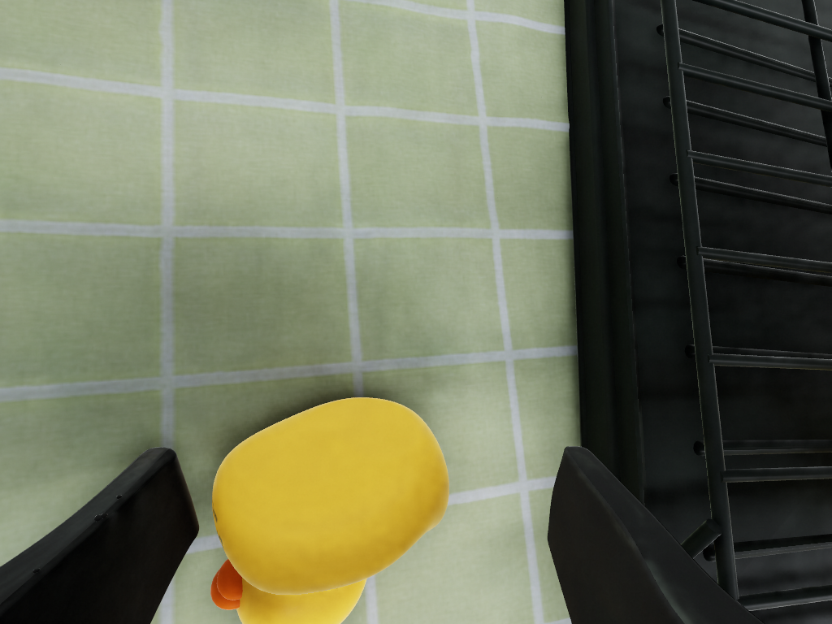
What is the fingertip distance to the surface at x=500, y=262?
82mm
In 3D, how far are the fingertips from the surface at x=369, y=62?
125mm
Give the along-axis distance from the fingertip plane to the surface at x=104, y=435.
16mm
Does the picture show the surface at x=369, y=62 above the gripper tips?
yes
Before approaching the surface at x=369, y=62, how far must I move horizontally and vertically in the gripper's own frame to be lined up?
left: 4mm / up: 85mm
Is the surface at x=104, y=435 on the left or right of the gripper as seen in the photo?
left
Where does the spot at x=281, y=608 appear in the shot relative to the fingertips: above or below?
below
